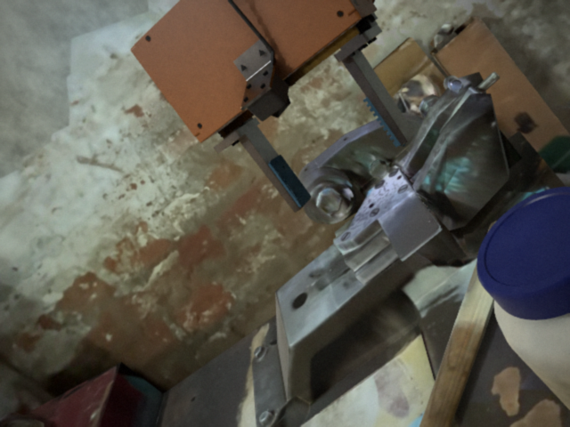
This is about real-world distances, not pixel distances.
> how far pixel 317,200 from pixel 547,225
That's roughly 372 millimetres.
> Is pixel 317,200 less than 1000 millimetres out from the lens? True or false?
True.
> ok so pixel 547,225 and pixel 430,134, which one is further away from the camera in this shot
My answer is pixel 430,134.
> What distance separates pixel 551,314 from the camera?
Maybe 363 millimetres.
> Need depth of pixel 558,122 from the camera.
I'd say 1092 millimetres.
